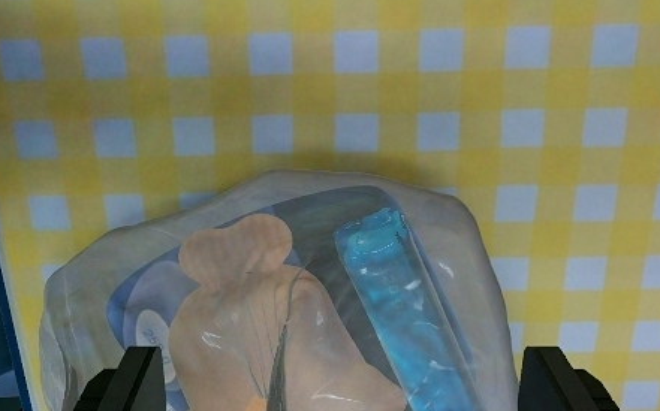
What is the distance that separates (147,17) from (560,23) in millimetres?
263

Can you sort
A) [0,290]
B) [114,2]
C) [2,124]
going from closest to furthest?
[114,2] → [2,124] → [0,290]

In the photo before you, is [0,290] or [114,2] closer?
[114,2]

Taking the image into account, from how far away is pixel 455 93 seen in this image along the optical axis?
1.406 ft

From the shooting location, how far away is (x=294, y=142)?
44.2 centimetres

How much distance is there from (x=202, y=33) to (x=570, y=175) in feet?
0.870

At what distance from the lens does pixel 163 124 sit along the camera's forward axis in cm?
43.8

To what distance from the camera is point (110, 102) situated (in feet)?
1.419

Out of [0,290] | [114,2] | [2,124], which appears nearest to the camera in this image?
[114,2]

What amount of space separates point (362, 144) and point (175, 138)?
12.8 cm

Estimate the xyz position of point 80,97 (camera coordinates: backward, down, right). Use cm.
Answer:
(-43.2, -7.2, -16.8)

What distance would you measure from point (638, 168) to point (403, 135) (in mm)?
162

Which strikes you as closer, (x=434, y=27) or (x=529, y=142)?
(x=434, y=27)

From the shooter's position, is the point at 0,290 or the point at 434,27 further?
the point at 0,290

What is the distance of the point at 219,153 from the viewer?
1.459 feet

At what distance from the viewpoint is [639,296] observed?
48.1 centimetres

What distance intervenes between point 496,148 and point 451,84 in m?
0.055

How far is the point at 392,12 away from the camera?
0.410 m

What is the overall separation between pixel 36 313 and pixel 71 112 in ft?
0.534

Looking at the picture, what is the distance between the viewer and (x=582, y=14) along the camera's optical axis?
41.0cm

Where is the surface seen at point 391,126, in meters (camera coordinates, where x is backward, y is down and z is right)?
(-0.437, -0.054, 0.041)

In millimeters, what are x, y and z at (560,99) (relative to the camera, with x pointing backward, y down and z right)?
(-429, -70, 151)

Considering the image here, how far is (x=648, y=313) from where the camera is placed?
0.486 meters
